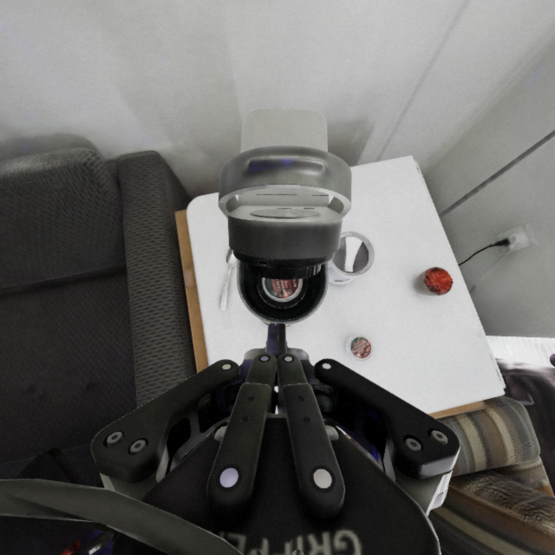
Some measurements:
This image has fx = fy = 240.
the small pot at (442, 283) further from lens than the grey coffee machine at (266, 181)
(yes/no)
=> yes
From where this photo was taken, how far away is the silver spoon at (224, 298) (centimetres)? Digits only.
=> 55.1
The point at (5, 324) from the small pot at (442, 283), distance (centimetres)? Digits only.
=> 124.1
The point at (34, 441) from the point at (396, 421), distance (centimetres)? Digits only.
=> 106.4
The point at (12, 176) further away than the point at (31, 309)? (yes/no)
=> no
Depth reading at the white coffee pod at (358, 342) (centimetres)? Digits only.
=> 49.4
I want to know how far the point at (5, 324) is from the camera. Use centimetres. Digits only.
=> 77.7
Say the depth of the point at (369, 272). Use centimetres. Digits only.
=> 57.1
